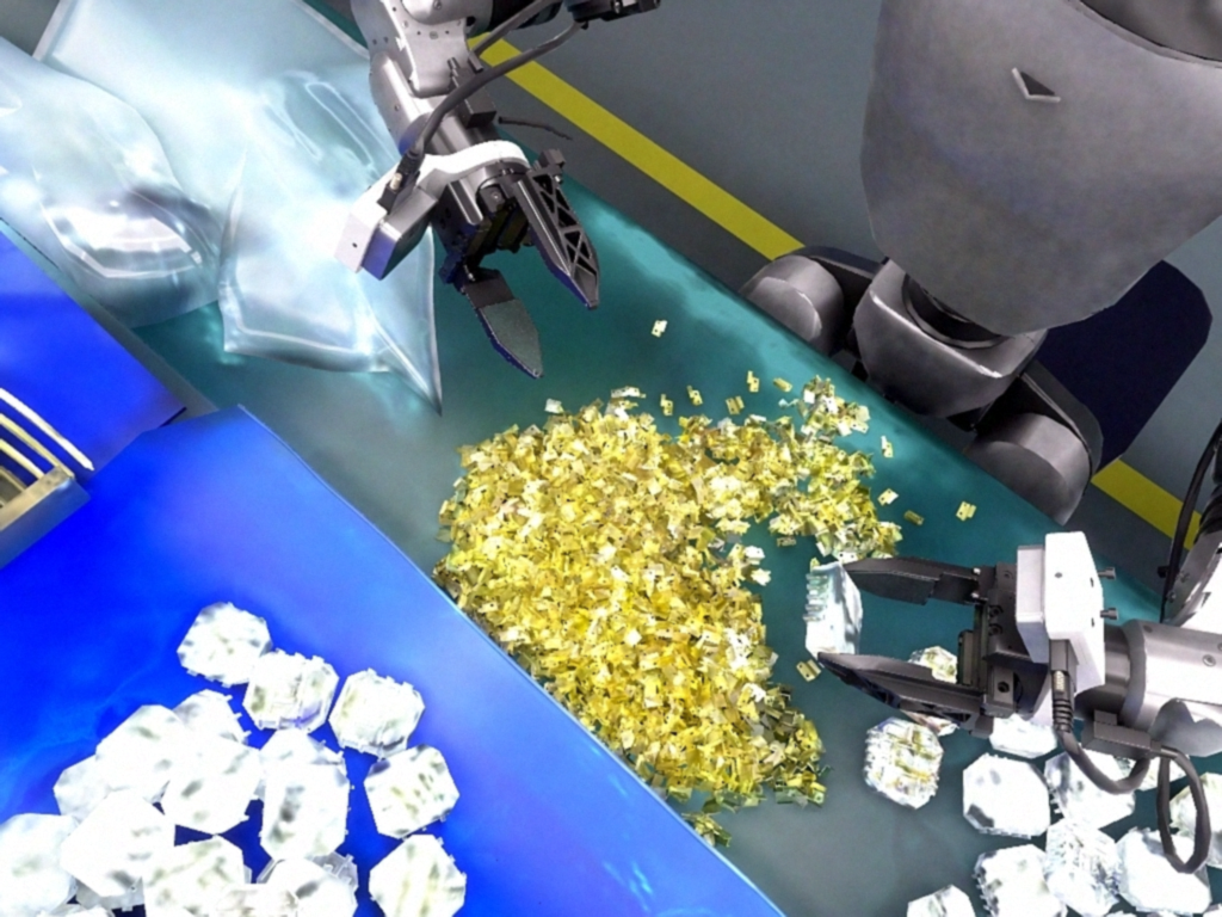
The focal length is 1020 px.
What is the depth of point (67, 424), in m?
0.683
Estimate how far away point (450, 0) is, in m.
0.565
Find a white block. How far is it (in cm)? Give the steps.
Position in the image: (429, 880)
Opposite edges: (369, 875), (466, 875)
Apparent size = 466 - 369 = 97 px
Physical size ~ 5.2 cm
Distance from the camera = focal length * physical size / apparent size = 1020 * 5.2 / 97 = 54.7 cm
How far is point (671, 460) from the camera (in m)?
0.706
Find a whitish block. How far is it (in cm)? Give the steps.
Position in the image: (838, 596)
Opposite edges: (828, 564), (836, 652)
Apparent size = sqrt((836 - 828)**2 + (652 - 564)**2) = 88 px
Physical size ~ 4.6 cm
Distance from the camera = focal length * physical size / apparent size = 1020 * 4.6 / 88 = 53.3 cm
